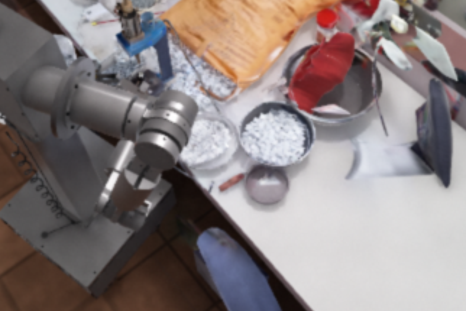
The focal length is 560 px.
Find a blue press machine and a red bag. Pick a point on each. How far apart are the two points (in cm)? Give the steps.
Blue press machine: at (152, 36), depth ≈ 200.8 cm
Red bag: at (307, 88), depth ≈ 201.7 cm
Gap in the image plane ≈ 58.7 cm
Depth gap = 201.7 - 200.8 = 0.9 cm
Distance = sqrt(gap in the image plane^2 + depth gap^2) = sqrt(58.7^2 + 0.9^2) = 58.7 cm
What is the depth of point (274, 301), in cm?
211.3
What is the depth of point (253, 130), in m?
2.064
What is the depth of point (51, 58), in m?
1.420
